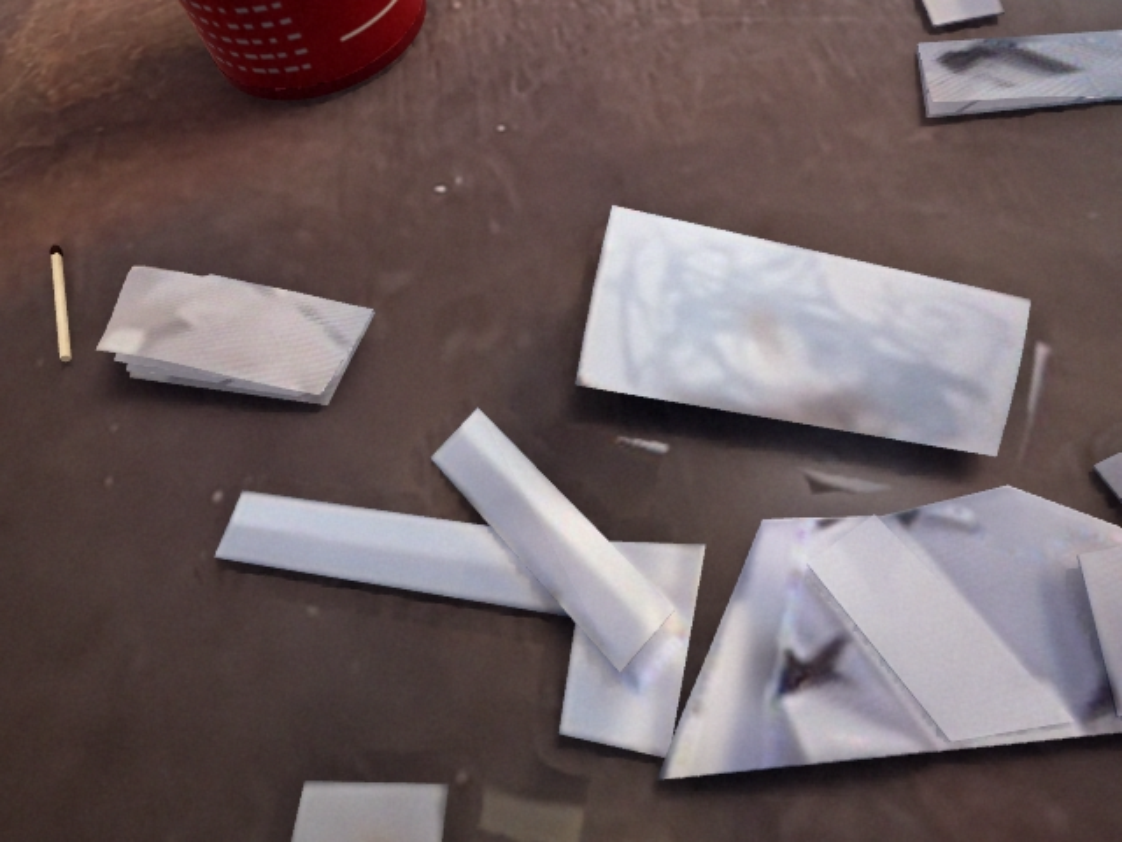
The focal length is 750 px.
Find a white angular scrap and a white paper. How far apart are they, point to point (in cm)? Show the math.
White angular scrap: pixel (1021, 549), depth ≈ 12.5 cm
White paper: pixel (866, 367), depth ≈ 13.5 cm
Gap in the image plane ≈ 3.8 cm
Depth gap = 13.5 − 12.5 = 1.0 cm
Distance = √(gap in the image plane² + depth gap²) = √(3.8² + 1.0²) = 3.9 cm
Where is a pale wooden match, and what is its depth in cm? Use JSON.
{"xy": [56, 271], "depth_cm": 18.7}
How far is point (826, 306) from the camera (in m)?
0.14
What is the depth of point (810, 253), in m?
0.15
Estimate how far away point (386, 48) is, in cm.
20.6
